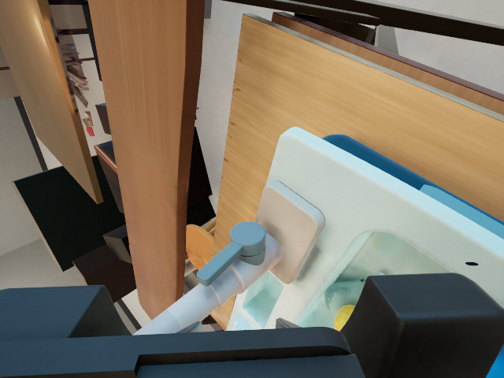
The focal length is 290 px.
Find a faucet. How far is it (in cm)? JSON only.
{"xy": [306, 225], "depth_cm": 18.9}
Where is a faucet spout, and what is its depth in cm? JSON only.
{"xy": [235, 277], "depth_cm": 19.3}
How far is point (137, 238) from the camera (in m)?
0.462
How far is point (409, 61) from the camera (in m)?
0.208
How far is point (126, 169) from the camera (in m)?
0.372
